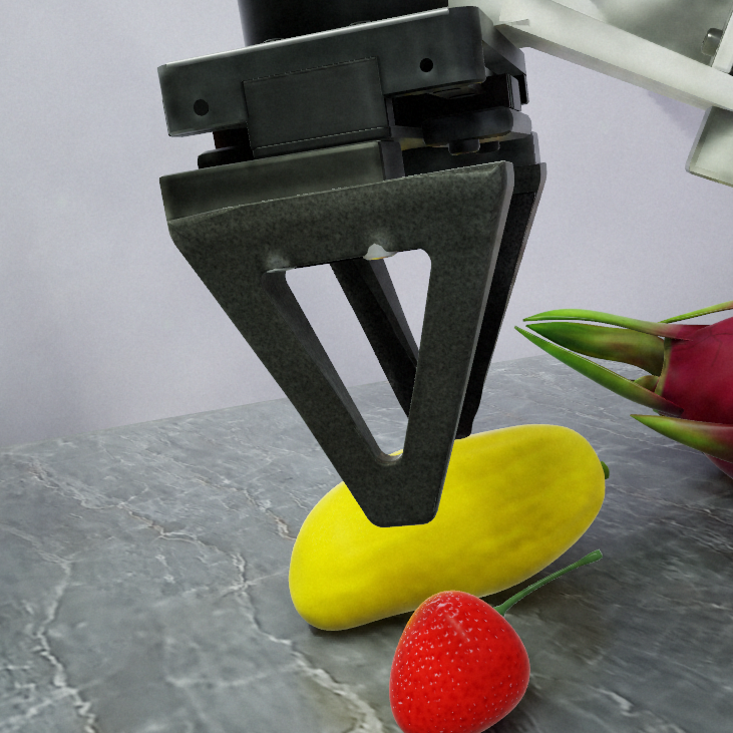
What is the direct line distance between the red dragon fruit at column 689, row 400 and the spot at column 9, row 695?
That's roughly 29.3cm.
What is the distance between the spot at column 440, row 49 and the spot at column 254, row 416, measured point to point?
44.8cm or so.
Tell me if the spot at column 510, row 118 is beyond 16cm from the camera.
Yes.
Which one is deeper in the image, the red dragon fruit at column 689, row 400 or the spot at column 591, row 25?
Probably the red dragon fruit at column 689, row 400.
How far away does the spot at column 174, row 226 sit from the point where this was shot?
Roughly 19.0cm.
